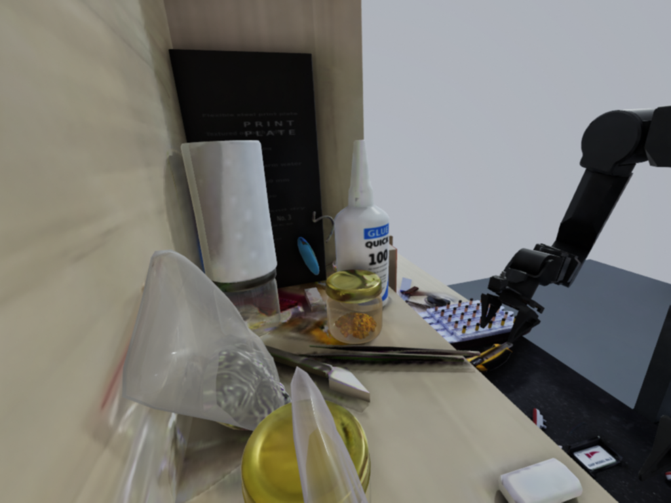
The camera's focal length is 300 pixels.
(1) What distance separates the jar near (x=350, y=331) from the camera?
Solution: about 222 mm
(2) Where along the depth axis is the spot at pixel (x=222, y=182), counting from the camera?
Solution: about 197 mm
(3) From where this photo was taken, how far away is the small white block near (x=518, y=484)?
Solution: about 124 mm
